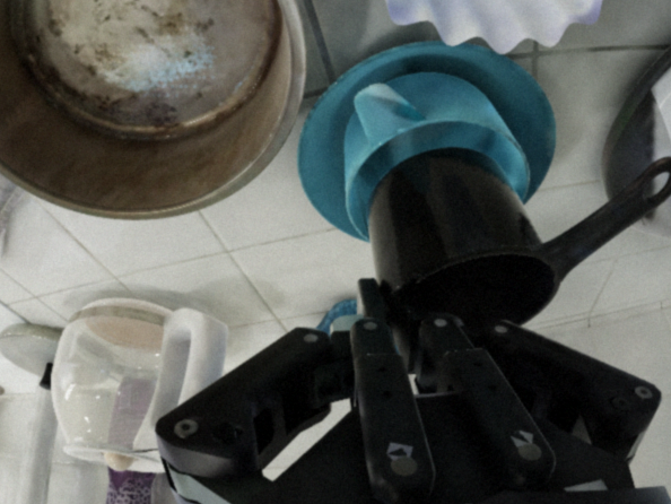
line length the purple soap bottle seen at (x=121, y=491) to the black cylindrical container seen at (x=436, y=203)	19.1 inches
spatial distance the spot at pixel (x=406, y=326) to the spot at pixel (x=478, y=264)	3.4 inches
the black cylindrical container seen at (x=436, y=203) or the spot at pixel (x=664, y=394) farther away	The spot at pixel (x=664, y=394)
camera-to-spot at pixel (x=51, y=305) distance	14.6 inches
